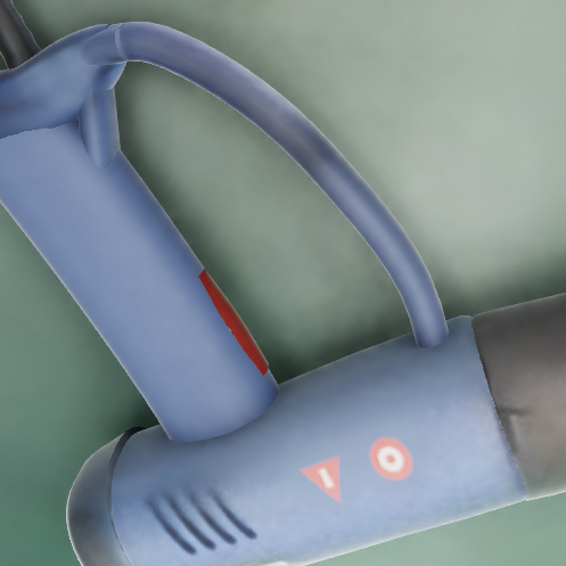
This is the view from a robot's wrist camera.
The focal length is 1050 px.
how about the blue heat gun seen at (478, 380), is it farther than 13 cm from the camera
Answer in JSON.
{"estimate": true}
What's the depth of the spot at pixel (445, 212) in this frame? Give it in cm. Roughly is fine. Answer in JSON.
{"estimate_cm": 36}
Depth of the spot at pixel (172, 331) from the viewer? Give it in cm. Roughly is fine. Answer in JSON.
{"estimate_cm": 33}
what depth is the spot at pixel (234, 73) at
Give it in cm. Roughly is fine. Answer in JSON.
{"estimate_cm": 31}
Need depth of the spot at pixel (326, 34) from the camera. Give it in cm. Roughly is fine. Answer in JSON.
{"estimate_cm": 34}
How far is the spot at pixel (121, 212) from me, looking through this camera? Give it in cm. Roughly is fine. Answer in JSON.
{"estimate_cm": 32}
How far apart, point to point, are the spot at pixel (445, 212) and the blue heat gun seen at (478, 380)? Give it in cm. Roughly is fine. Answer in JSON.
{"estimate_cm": 7}
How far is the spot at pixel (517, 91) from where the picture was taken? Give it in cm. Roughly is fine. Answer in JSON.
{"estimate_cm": 34}
